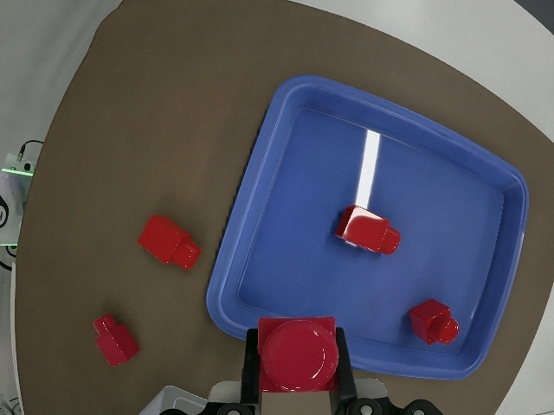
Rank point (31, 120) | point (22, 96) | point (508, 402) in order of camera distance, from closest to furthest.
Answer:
point (508, 402) < point (22, 96) < point (31, 120)

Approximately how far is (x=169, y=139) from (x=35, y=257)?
0.884ft

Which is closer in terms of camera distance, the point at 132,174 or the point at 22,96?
the point at 132,174

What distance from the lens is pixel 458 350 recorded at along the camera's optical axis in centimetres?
25.1

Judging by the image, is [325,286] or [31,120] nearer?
[325,286]

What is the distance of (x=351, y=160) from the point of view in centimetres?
26.7

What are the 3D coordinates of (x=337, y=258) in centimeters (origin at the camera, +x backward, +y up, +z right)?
(-26.1, -5.1, 6.0)

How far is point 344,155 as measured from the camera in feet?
0.88

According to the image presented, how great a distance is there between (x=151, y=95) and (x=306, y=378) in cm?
31.9

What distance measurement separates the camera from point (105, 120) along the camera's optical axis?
0.912 feet

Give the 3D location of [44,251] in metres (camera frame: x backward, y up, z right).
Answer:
(-0.274, -0.060, -0.321)

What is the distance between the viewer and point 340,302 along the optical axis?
259mm

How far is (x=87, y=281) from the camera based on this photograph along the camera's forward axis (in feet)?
0.89

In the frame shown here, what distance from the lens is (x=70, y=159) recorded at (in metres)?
0.28

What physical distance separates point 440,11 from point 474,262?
368 millimetres

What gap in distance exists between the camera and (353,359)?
22.7cm

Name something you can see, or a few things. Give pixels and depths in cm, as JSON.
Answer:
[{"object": "red block", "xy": [309, 359], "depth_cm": 7.8}]

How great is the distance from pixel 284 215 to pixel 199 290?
117 mm
